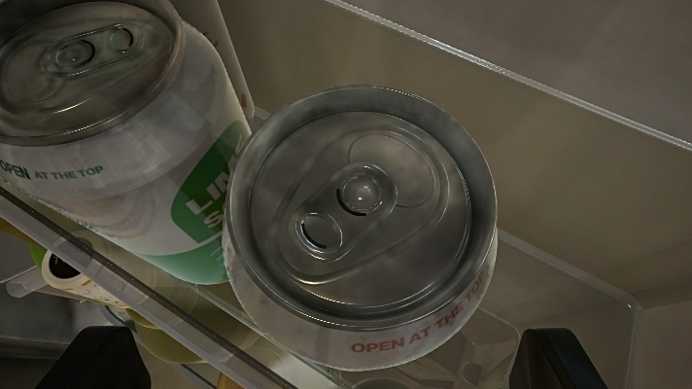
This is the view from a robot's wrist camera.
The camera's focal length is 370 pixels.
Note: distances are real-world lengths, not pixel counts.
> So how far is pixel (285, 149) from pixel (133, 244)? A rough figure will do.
0.07m
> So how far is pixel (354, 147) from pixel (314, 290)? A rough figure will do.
0.03m
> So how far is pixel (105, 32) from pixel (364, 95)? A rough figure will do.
0.07m
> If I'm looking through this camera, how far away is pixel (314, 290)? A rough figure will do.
0.07m
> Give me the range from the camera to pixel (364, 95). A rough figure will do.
0.09m
